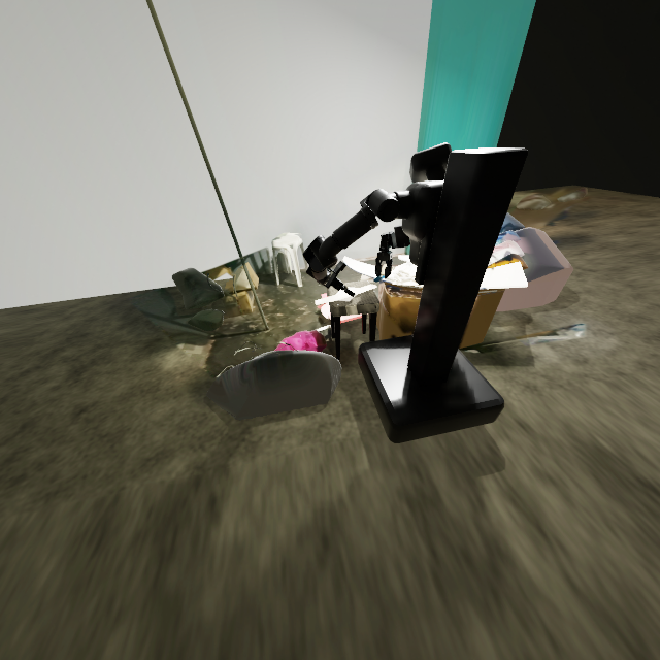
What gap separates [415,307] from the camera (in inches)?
62.93

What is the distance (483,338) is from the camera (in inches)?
72.46

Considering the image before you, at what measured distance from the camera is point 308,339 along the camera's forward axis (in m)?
1.827

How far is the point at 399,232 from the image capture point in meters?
1.354

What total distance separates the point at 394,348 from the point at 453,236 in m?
0.786

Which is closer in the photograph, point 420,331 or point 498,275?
point 420,331

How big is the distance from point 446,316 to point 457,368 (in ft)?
1.611

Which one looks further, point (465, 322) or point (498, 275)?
point (498, 275)

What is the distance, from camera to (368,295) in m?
1.595

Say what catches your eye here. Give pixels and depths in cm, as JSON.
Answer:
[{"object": "wicker stool", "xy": [336, 310], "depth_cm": 152.3}]

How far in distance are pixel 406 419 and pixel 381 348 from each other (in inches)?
18.88

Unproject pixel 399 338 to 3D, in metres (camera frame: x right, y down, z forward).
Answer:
(0.437, 0.055, 1.549)

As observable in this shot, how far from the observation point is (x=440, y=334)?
1041mm

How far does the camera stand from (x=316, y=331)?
1.945 m

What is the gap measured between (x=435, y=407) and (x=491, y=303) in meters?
0.921

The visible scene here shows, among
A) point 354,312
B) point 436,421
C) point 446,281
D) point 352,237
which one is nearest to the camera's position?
point 446,281

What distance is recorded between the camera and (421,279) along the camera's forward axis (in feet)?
3.427

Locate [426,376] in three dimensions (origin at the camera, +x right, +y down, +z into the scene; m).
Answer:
(0.469, 0.228, 1.201)
